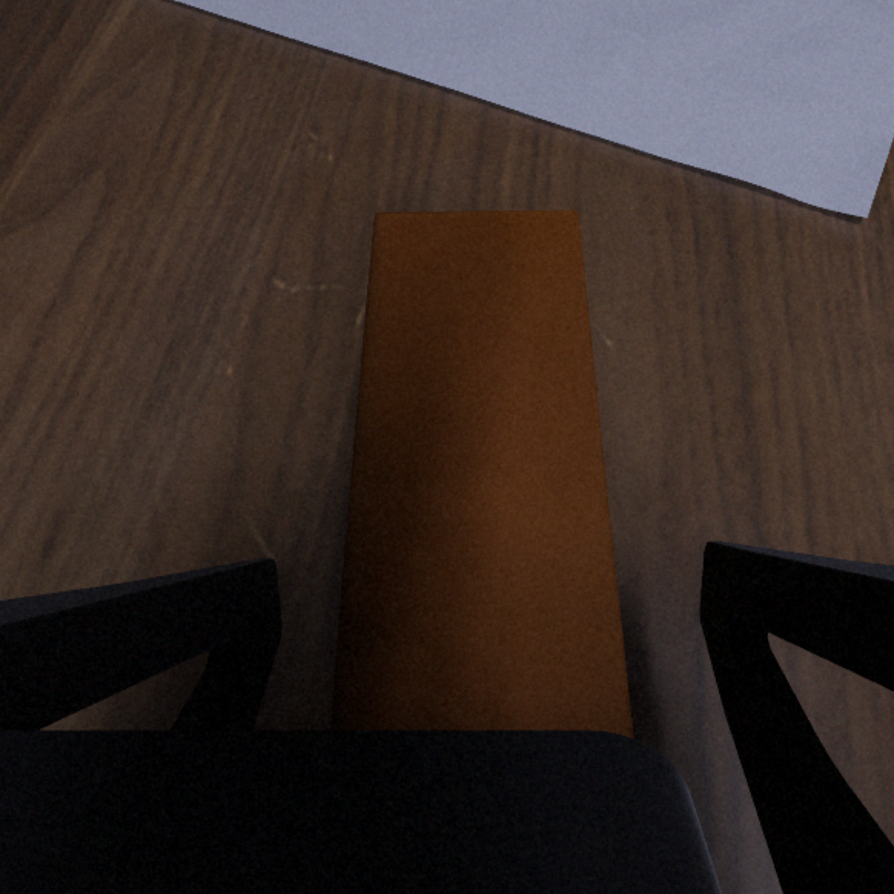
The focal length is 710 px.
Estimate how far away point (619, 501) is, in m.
0.16
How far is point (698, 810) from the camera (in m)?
0.13
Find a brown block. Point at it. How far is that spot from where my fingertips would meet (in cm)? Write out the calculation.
Where the fingertips would meet: at (489, 586), depth ≈ 11.8 cm
Brown block: at (501, 311), depth ≈ 12.1 cm
Ahead = object depth - fingertip depth = 12.1 - 11.8 = 0.3 cm
Right of the fingertips ≈ 0.2 cm
Down from the fingertips ≈ -4.6 cm
Straight-line distance = √(ahead² + right² + down²) = √(0.3² + 0.2² + (-4.6)²) = 4.6 cm
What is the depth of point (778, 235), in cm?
20.2
